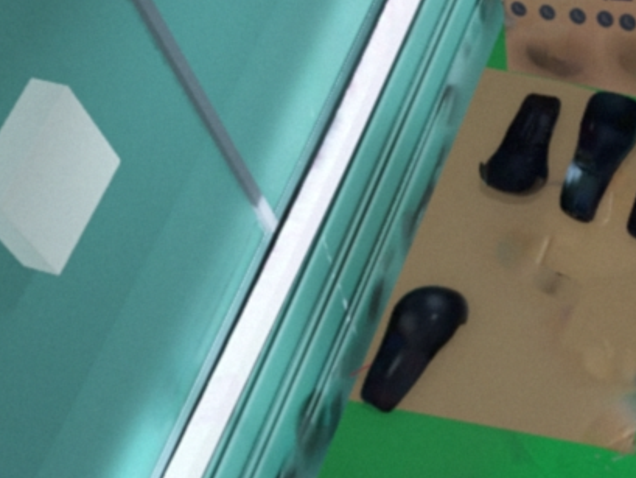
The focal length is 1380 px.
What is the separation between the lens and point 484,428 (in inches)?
54.11

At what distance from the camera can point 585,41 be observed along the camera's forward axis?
1477 millimetres

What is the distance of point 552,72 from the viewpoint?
5.055 ft

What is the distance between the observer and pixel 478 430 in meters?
1.38

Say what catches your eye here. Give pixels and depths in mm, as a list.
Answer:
- black plastic housing (607,114): 1487 mm
- green work mat (515,467): 1347 mm

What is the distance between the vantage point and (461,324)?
1.42 metres
